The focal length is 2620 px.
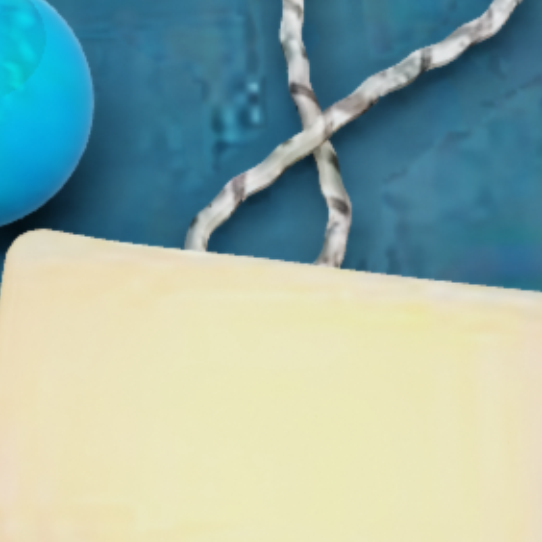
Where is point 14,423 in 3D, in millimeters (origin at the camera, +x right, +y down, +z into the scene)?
(-44, 26, 449)

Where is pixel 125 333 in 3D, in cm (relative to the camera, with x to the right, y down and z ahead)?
(-2.6, 1.1, 46.1)

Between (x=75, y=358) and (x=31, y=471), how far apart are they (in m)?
0.024

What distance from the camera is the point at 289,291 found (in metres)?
0.468

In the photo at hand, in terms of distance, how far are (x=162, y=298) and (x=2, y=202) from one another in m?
0.041

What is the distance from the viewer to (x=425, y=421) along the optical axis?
45.4 cm

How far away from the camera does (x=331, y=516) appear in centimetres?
44.2

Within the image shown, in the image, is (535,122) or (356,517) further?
(535,122)

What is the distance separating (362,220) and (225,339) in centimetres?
6.6

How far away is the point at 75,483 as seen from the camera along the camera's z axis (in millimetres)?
443

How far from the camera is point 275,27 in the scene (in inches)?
21.44

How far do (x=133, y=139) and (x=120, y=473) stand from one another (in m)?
0.102

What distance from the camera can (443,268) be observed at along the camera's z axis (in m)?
0.513

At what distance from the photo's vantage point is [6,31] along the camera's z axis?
480 millimetres

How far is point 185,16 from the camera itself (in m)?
0.545
